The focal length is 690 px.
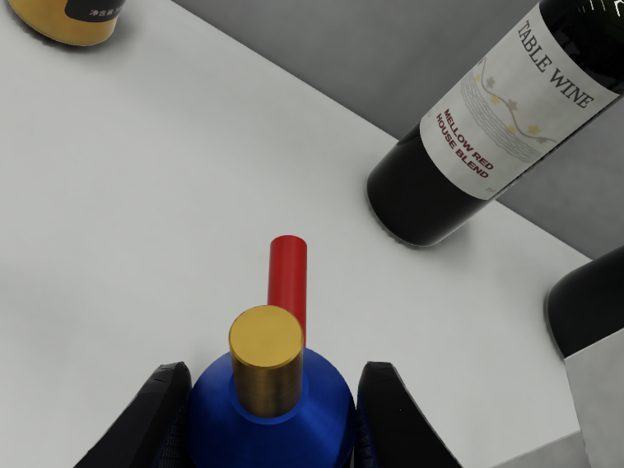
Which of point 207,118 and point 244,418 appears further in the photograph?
point 207,118

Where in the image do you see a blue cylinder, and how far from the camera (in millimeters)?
(302, 431), 101 millimeters

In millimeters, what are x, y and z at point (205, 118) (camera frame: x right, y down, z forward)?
(-57, -62, 369)

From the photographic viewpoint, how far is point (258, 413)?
9.9 centimetres

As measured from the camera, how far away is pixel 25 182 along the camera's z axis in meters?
0.28

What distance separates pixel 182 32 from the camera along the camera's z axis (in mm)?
398

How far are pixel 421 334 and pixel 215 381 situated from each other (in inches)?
10.84

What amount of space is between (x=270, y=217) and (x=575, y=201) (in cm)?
24.6

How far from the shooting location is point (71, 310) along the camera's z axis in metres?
0.26

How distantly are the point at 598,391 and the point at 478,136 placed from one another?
0.789 feet

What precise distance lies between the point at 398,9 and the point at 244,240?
0.17 meters

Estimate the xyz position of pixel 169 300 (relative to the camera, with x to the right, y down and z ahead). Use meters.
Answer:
(-0.060, 0.028, 0.292)

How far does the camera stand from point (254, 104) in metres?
0.40

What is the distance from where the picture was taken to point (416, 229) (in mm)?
393

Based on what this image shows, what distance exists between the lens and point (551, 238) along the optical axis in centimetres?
51.1

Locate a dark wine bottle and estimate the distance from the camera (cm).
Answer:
(484, 153), 35.1 cm

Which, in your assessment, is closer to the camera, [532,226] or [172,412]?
[172,412]

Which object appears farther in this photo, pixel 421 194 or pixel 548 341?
pixel 548 341

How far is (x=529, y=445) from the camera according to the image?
1.218 feet
